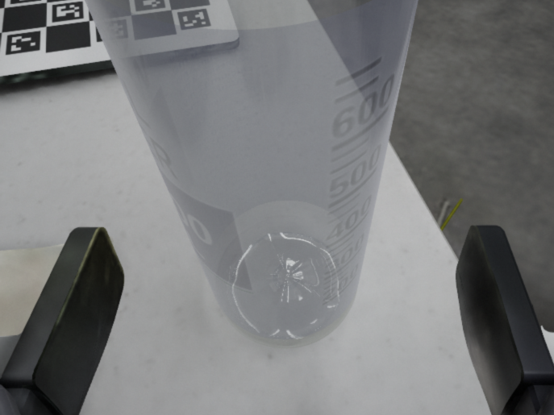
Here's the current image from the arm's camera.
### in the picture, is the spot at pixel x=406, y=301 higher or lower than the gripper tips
Lower.

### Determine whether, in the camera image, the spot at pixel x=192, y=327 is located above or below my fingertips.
Below.

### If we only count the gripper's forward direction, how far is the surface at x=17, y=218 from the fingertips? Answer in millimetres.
101mm.

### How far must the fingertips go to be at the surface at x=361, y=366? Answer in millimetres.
133mm.

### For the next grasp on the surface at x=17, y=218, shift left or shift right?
Left.

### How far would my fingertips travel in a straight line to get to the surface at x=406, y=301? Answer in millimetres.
143mm.

